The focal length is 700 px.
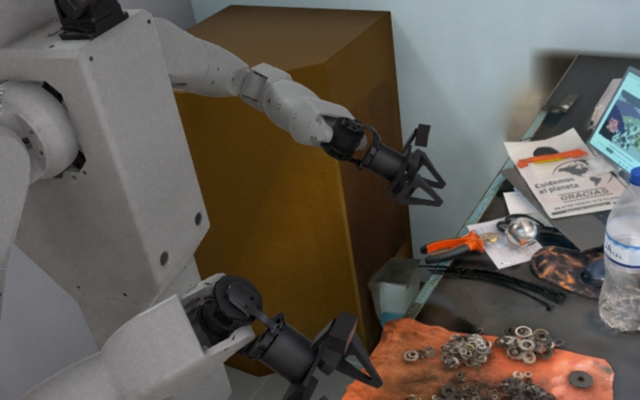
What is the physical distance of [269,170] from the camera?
219.6 cm

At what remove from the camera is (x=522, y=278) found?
1.299 metres

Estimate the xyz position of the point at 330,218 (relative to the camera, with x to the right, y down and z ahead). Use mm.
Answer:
(35, 63, 2333)

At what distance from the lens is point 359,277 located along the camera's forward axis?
8.205 ft

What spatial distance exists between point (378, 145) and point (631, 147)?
55.7cm

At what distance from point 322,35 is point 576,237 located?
1.195m

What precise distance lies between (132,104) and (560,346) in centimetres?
78.5

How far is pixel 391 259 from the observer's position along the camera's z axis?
2628mm

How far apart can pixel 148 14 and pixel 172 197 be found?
0.999 ft

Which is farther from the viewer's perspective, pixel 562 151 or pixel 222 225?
pixel 222 225

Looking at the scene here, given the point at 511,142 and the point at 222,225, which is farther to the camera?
the point at 222,225

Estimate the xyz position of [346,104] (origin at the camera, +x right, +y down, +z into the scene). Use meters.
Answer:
(0.083, -0.301, 2.202)

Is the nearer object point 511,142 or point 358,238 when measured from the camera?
point 511,142

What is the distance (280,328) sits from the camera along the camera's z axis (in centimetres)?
86.3

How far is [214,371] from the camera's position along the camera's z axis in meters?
1.503

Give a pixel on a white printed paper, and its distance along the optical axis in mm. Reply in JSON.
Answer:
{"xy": [551, 192], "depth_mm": 1456}

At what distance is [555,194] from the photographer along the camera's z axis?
1.446 m

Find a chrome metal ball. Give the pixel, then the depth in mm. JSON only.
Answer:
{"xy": [523, 227], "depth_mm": 1344}

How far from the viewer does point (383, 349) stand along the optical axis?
1188 millimetres
